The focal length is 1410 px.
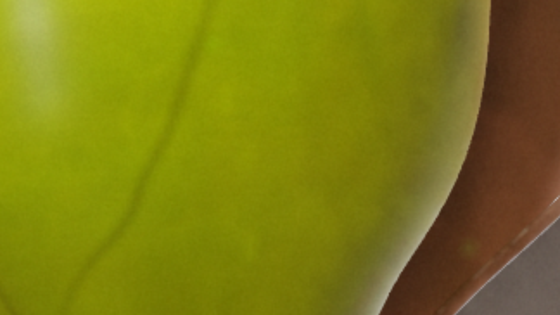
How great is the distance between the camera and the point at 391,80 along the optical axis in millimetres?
96

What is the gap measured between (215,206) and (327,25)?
14 mm

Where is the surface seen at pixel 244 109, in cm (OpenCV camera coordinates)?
(-0.2, -0.3, 9.1)

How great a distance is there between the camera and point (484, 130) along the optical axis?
0.132m

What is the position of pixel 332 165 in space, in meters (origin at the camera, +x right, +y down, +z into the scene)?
(0.004, 0.001, 0.095)

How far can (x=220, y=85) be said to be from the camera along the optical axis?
90 millimetres

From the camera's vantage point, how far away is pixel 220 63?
0.292 feet

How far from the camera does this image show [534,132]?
12.9cm

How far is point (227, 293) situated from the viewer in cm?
9.7

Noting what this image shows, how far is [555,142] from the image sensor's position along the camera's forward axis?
0.418 ft

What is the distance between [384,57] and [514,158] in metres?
0.038

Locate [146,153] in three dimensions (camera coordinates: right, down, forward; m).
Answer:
(-0.009, 0.000, 0.090)

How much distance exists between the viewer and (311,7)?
91 millimetres

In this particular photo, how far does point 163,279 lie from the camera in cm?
9.5
